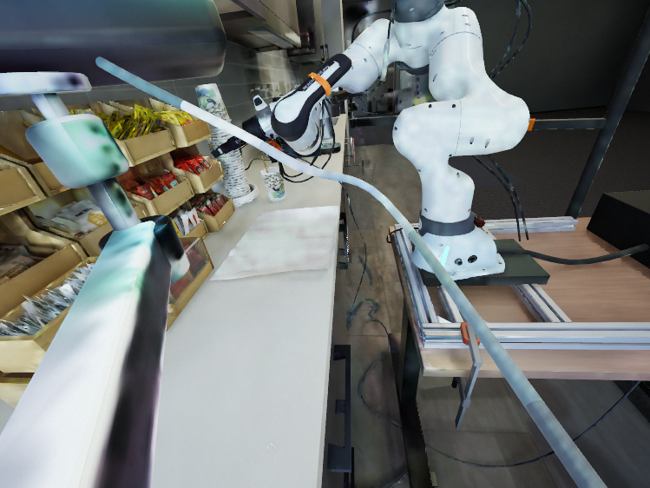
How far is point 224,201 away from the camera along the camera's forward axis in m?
0.936

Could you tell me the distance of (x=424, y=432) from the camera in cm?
105.7

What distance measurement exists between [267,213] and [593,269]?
0.964 metres

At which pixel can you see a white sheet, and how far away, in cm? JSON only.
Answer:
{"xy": [301, 236], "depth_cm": 75.7}

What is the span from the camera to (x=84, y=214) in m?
0.534

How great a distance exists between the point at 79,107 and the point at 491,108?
87.8 centimetres

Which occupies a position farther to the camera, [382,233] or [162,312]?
[382,233]

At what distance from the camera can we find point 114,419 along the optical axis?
0.216 feet

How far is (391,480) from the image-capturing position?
37.18 inches

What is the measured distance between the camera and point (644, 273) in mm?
674

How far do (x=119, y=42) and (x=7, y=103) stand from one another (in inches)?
26.95

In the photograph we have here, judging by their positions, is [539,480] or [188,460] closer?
[188,460]

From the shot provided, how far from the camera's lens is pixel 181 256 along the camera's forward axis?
0.170 m

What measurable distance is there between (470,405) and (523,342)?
0.801 metres

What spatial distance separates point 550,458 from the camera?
947 millimetres

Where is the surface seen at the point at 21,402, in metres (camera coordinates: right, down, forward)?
(-0.076, 0.040, 0.067)

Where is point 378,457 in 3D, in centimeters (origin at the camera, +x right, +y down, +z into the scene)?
(20.6, 81.6, 100.6)

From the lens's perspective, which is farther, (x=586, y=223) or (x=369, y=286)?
(x=369, y=286)
